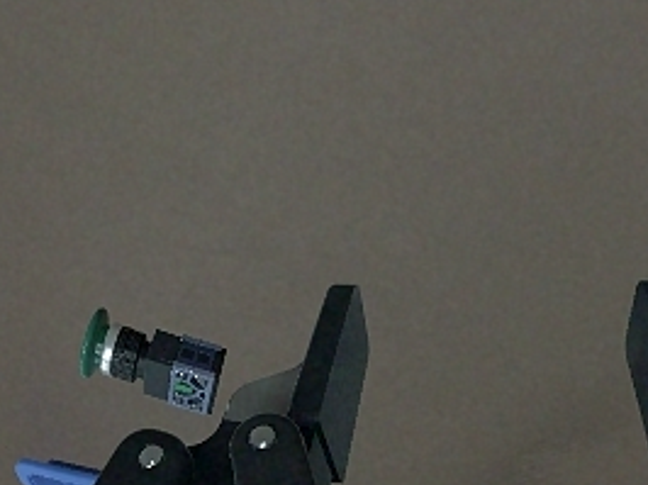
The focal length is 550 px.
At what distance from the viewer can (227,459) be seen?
87 mm

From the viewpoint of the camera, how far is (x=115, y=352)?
281 millimetres

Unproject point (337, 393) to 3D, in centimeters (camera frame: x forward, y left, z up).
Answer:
(10.0, -0.2, -2.8)

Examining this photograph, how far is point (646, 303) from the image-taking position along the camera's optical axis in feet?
0.311

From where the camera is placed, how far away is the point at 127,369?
28.3 cm

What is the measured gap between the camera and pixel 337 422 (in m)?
0.099

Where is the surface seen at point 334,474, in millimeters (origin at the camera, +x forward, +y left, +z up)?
(97, 0, -43)

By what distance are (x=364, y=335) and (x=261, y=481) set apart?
5.3cm

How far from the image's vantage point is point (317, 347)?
102 mm

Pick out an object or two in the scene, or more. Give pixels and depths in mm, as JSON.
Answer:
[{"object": "green push button", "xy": [186, 371], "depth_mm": 281}]

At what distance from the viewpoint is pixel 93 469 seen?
41.4cm

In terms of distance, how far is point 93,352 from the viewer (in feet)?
0.922
